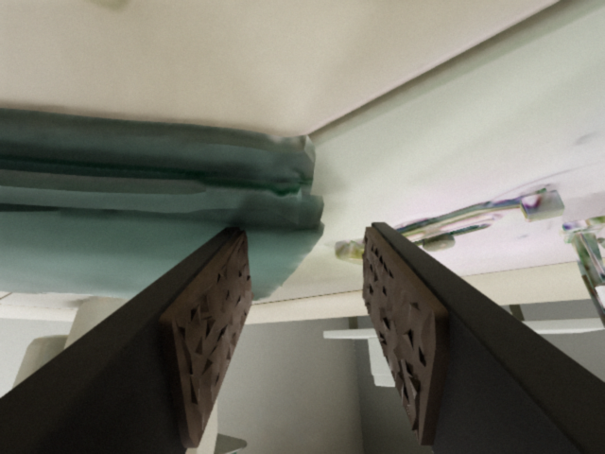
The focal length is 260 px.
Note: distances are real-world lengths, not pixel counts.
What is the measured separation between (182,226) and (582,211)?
14.0cm

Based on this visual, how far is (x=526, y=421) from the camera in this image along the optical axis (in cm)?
2.3

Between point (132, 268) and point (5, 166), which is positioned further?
point (132, 268)

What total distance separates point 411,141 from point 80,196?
78 mm

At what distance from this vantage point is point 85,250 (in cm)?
9.0

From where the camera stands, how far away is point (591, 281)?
9.1 cm

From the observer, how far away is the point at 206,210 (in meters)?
0.07

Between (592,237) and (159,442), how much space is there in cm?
13.3

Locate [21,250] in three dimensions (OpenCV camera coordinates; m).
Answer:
(-0.094, 0.008, 0.089)

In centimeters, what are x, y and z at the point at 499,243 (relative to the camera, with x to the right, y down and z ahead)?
(9.5, 0.8, 12.7)

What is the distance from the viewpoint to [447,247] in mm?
103

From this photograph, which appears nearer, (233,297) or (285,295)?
(233,297)

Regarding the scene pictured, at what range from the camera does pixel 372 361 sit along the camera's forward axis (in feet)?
4.96

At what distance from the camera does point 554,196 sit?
0.08m

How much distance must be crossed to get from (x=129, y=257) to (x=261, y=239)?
5.3 centimetres

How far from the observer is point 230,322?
60 millimetres

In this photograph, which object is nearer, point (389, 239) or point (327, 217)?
point (389, 239)
